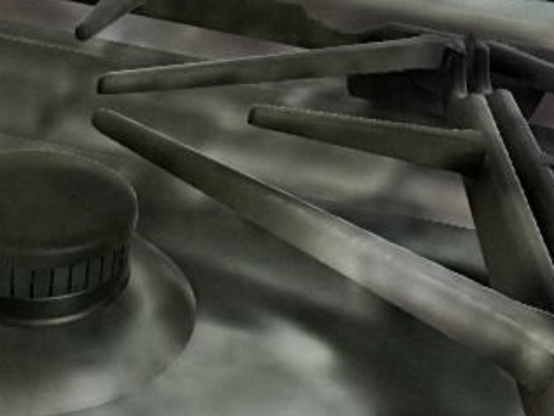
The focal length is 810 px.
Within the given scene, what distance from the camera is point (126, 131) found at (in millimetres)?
191

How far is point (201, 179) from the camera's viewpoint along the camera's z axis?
0.596 ft

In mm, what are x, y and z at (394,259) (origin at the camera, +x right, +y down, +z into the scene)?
(23, 10, 160)

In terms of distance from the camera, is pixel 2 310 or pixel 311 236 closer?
pixel 311 236

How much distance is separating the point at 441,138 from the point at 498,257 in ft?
0.144

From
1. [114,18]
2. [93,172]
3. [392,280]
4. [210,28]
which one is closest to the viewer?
[392,280]

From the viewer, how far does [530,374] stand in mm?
148

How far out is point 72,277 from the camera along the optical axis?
0.722 ft

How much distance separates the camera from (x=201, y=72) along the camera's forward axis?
0.776 ft

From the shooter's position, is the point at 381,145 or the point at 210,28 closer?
the point at 381,145

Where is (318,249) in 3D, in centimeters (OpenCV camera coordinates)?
(0.9, 0.8, 16.9)

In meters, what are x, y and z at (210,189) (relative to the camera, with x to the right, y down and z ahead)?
(-0.015, -0.004, 0.181)

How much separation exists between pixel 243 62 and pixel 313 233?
9.6 centimetres

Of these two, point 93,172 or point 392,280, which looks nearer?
point 392,280

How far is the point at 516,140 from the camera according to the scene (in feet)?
0.756

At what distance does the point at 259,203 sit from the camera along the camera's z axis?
174mm

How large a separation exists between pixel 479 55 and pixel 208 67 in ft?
0.396

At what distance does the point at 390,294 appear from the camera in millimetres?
162

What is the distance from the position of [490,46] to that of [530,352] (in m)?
0.195

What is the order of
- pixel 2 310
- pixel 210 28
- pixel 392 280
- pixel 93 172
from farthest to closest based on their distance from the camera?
pixel 210 28, pixel 93 172, pixel 2 310, pixel 392 280

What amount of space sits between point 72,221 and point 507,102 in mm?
137

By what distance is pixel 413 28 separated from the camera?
31.6 centimetres

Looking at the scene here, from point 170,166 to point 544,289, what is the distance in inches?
3.31
